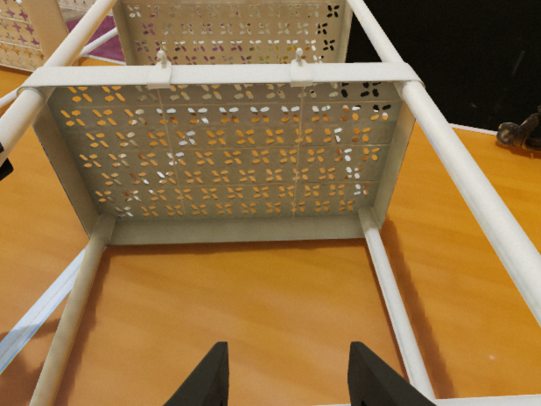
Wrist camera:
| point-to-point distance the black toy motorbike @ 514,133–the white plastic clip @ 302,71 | 40.5 cm. |
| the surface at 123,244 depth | 41.7 cm. |
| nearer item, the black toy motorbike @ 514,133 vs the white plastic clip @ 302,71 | The white plastic clip. |
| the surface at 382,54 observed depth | 34.9 cm. |
